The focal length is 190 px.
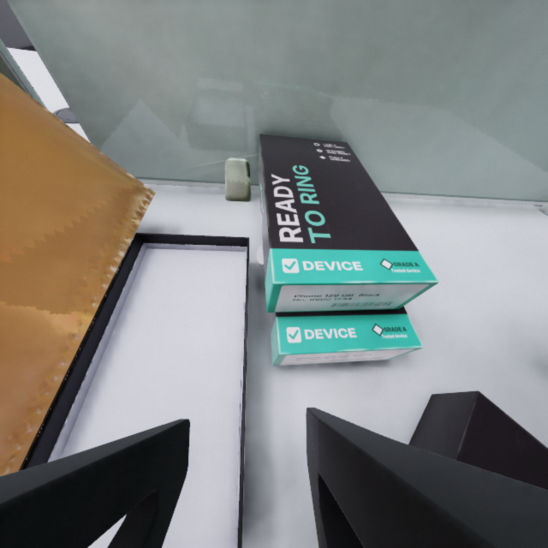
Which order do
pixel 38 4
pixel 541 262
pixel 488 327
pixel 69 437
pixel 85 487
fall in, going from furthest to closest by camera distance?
pixel 541 262 → pixel 488 327 → pixel 38 4 → pixel 69 437 → pixel 85 487

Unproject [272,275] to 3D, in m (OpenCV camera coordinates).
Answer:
(-0.001, 0.001, 0.110)

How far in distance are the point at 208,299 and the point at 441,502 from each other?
16.3 cm

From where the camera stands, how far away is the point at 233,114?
0.681 ft

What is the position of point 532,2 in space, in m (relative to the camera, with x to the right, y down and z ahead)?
(0.216, -0.227, 0.163)

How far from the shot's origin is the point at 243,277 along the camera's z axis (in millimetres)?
179

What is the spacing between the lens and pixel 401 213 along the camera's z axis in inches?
11.90

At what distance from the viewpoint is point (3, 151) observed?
0.116m

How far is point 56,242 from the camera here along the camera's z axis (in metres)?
0.122

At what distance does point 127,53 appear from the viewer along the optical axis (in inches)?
6.58

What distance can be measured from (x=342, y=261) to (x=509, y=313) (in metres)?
0.244

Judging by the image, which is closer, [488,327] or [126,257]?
[126,257]

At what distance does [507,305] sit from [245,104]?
0.365 meters

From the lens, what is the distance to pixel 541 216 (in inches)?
13.67

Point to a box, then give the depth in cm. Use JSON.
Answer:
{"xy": [336, 210], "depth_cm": 15.2}

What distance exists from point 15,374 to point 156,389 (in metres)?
0.063

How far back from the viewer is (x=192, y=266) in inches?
7.05

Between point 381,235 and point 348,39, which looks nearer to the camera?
point 381,235
